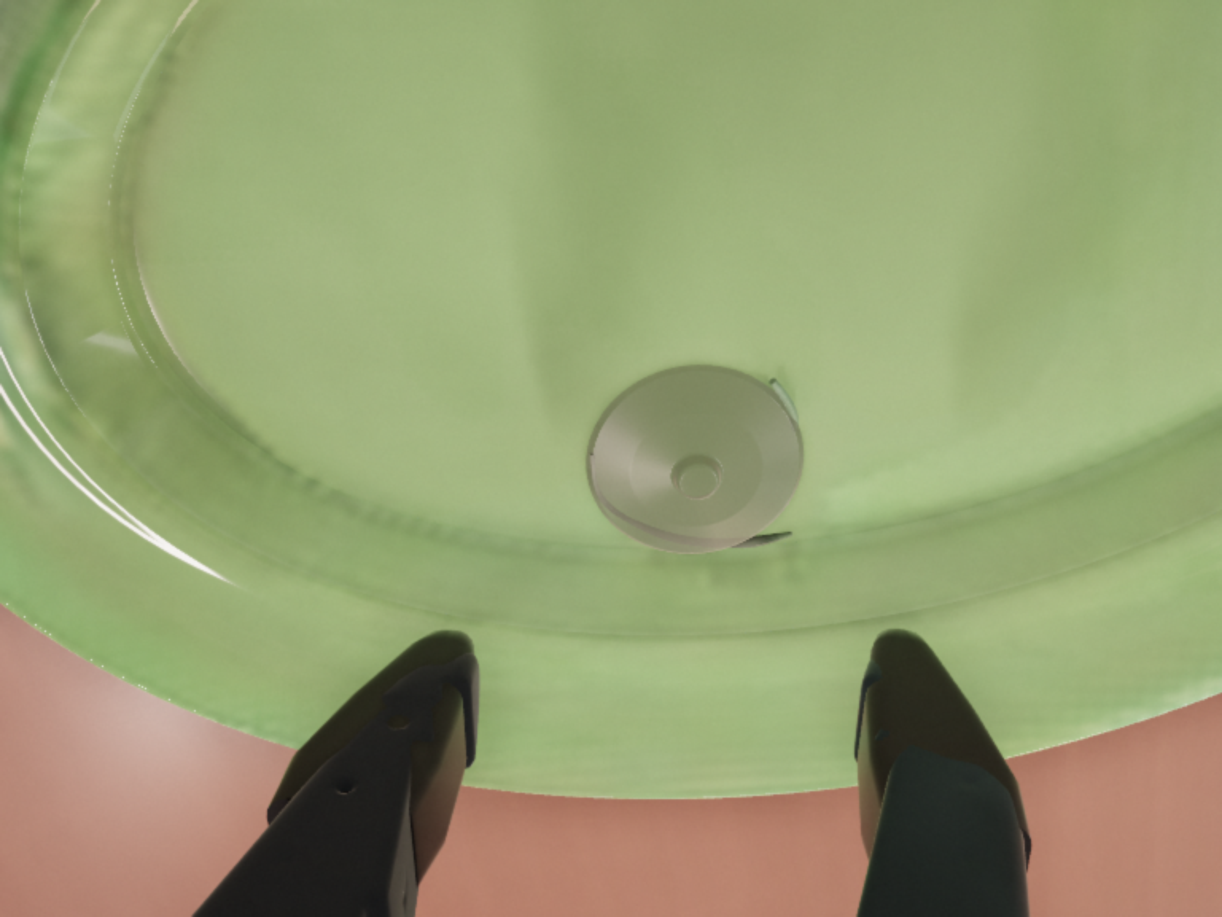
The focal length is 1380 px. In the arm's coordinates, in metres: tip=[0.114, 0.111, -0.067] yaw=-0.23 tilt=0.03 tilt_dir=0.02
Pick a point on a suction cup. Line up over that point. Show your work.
Suction cup: pixel (672, 432)
Spot straight below the gripper: (598, 507)
Offset right in the image ≈ 0.009 m
Offset up in the image ≈ 0.012 m
Image right, in the arm's axes = (cos(yaw), sin(yaw)) = (cos(-0.23), sin(-0.23)) = (0.974, -0.228)
Image up, in the arm's axes = (-sin(yaw), cos(yaw)) = (0.228, 0.974)
Move = offset right * image right + offset up * image up = 0.009 * (0.974, -0.228) + 0.012 * (0.228, 0.974) = (0.012, 0.010) m
Goal = tip + move = (0.114, 0.111) + (0.012, 0.010) = (0.126, 0.121) m
Length of the move = sqrt(0.012^2 + 0.010^2) = 0.016 m
Lined up before moving (within 0.02 m)? 0.016 < 0.02, so yes
